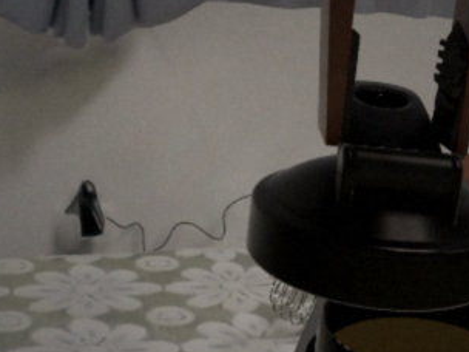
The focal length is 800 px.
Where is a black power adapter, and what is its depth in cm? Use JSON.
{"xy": [87, 207], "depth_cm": 119.2}
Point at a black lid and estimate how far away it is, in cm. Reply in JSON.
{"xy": [366, 221], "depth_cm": 24.9}
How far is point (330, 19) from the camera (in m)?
0.249
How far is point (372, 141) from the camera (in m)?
0.266
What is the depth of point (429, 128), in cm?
27.9
